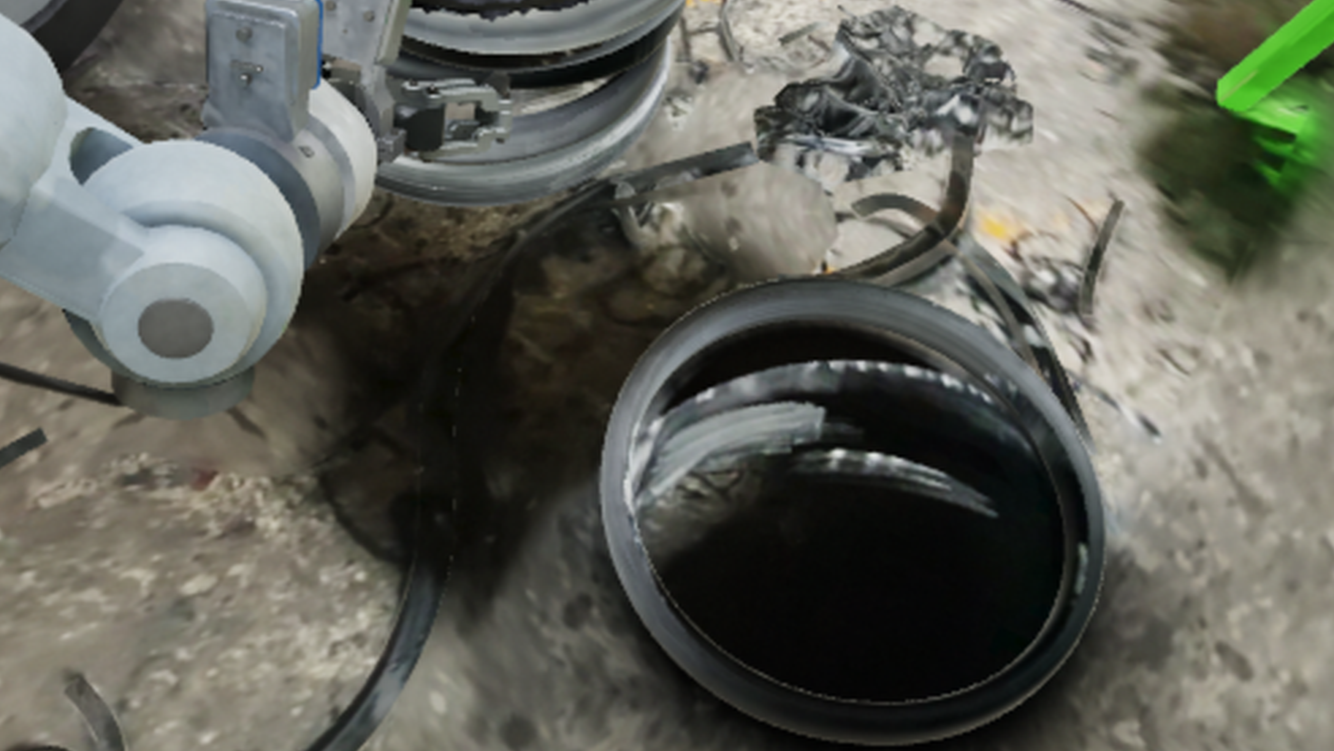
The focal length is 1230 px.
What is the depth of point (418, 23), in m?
0.677
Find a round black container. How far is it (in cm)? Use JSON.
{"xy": [722, 321], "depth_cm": 70.8}
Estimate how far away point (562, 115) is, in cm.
74.9
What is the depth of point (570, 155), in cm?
77.3
